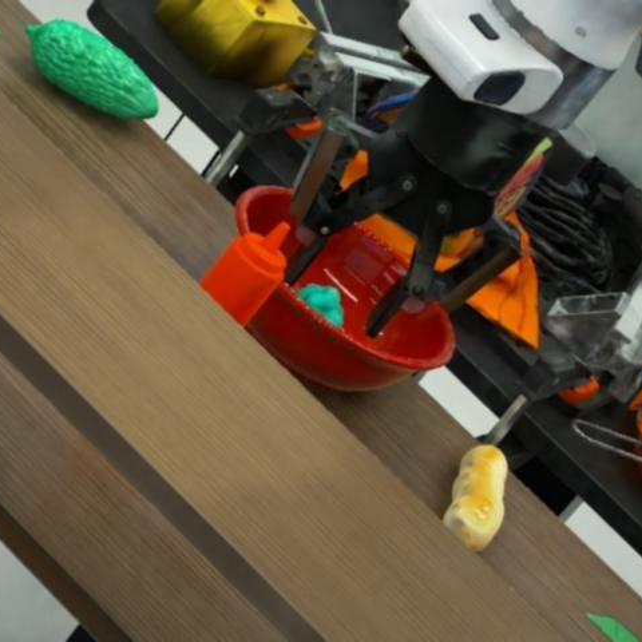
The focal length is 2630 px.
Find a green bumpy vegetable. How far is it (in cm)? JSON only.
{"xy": [117, 95], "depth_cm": 166.9}
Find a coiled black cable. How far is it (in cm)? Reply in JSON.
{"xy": [569, 213], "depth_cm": 187.7}
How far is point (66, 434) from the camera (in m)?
1.361
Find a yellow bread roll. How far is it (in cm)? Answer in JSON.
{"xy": [478, 524], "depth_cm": 151.1}
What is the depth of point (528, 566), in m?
1.555
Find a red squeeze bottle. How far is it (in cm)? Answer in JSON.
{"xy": [240, 294], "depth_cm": 143.9}
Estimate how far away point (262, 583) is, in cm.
110.5
